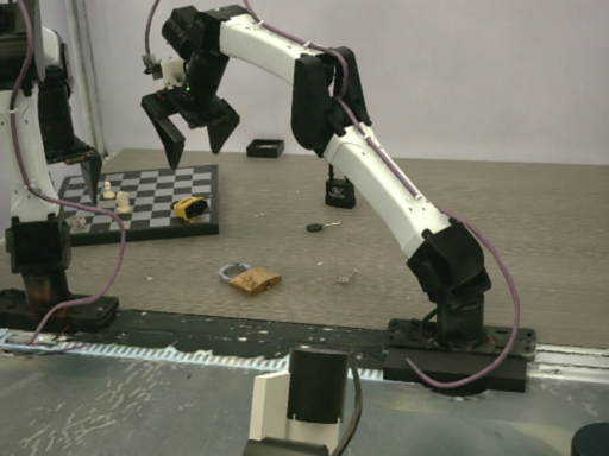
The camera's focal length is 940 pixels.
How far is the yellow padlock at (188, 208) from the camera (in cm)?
170.9
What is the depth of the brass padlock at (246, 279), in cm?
156.7
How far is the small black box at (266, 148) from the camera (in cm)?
202.8
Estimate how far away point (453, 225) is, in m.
1.231
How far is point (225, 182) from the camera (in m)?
1.903
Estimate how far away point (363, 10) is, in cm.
191.1
